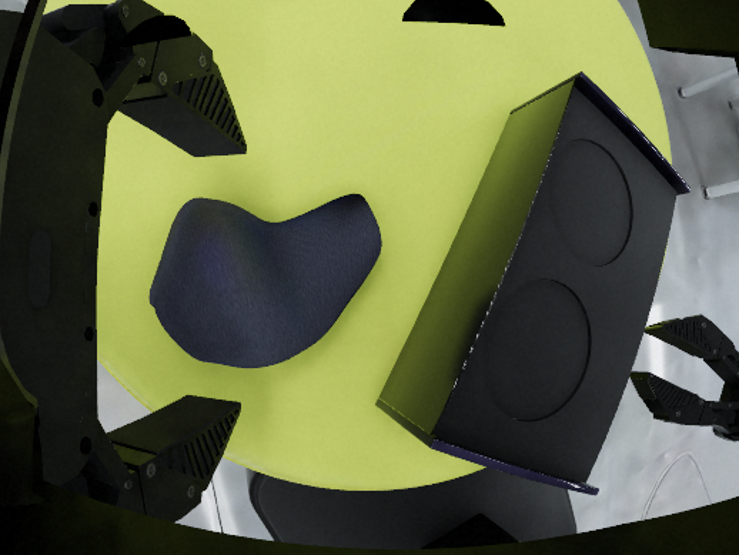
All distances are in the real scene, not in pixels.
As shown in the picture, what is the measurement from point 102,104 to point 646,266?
0.318 meters

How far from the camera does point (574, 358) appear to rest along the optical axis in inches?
9.51

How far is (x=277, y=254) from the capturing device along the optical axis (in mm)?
229

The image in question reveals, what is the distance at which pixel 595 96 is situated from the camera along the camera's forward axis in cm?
24.1

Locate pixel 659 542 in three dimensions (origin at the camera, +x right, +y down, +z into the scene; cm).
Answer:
(1.1, 1.1, 1.2)

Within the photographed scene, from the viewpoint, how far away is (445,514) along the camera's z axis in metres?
0.723

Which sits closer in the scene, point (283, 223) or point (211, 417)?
point (211, 417)

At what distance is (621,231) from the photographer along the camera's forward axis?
257mm

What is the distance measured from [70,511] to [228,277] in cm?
18.4

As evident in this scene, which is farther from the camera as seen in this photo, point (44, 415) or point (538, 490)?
point (538, 490)

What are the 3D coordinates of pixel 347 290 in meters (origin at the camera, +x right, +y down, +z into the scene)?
(-0.013, 0.007, 0.244)

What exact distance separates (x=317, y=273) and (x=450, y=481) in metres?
0.644

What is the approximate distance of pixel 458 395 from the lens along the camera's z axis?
213 millimetres

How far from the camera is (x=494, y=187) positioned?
27.4 centimetres

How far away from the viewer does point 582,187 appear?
246mm

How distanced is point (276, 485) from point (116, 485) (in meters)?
0.610

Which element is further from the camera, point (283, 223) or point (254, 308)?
point (283, 223)
